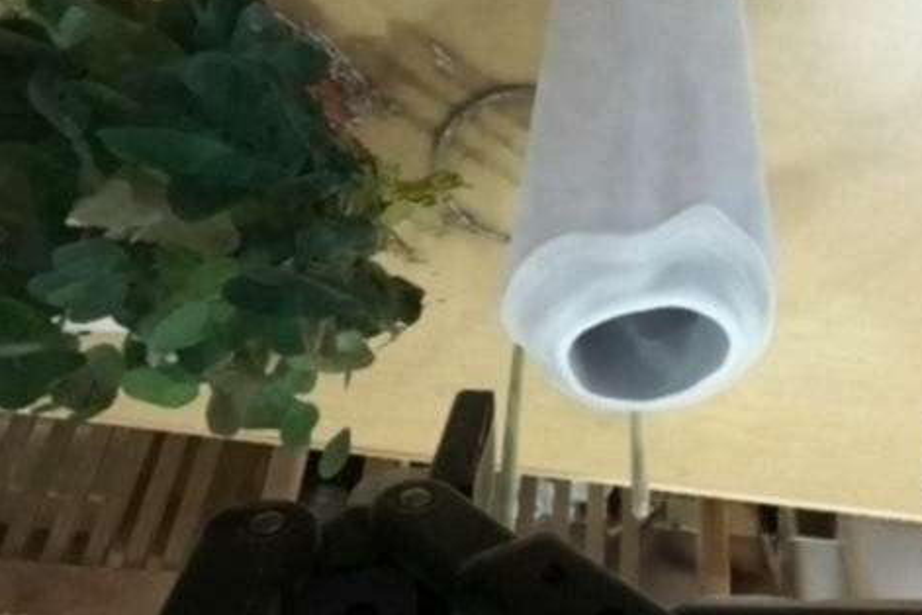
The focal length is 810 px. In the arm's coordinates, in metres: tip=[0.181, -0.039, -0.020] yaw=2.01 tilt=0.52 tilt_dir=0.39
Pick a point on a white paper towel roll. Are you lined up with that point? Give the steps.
White paper towel roll: pixel (680, 216)
Spot straight below the gripper: (687, 245)
Offset right in the image ≈ -0.003 m
Offset up in the image ≈ 0.008 m
Image right, in the arm's axes = (cos(yaw), sin(yaw)) = (cos(2.01), sin(2.01)) = (-0.425, 0.905)
Image up, in the arm's axes = (-sin(yaw), cos(yaw)) = (-0.905, -0.425)
Move = offset right × image right + offset up × image up = -0.003 × (-0.425, 0.905) + 0.008 × (-0.905, -0.425) = (-0.006, -0.006) m
Target = tip + move = (0.181, -0.039) + (-0.006, -0.006) = (0.175, -0.045) m
Distance to move = √((-0.006)² + (-0.006)²) = 0.008 m
Lined up (within 0.02 m)? 0.008 < 0.02, so yes
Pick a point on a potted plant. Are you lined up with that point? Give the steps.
Potted plant: pixel (153, 124)
Spot straight below the gripper: (687, 245)
Offset right in the image ≈ -0.161 m
Offset up in the image ≈ -0.013 m (as if seen from straight overhead; perspective puts the point's pixel above the landing spot)
Image right, in the arm's axes = (cos(yaw), sin(yaw)) = (cos(2.01), sin(2.01)) = (-0.425, 0.905)
Image up, in the arm's axes = (-sin(yaw), cos(yaw)) = (-0.905, -0.425)
Move = offset right × image right + offset up × image up = -0.161 × (-0.425, 0.905) + (-0.013) × (-0.905, -0.425) = (0.080, -0.140) m
Target = tip + move = (0.181, -0.039) + (0.080, -0.140) = (0.261, -0.179) m
Distance to move = √(0.080² + (-0.140)²) = 0.161 m
Lined up (within 0.02 m)? 0.161 ≥ 0.02, so no
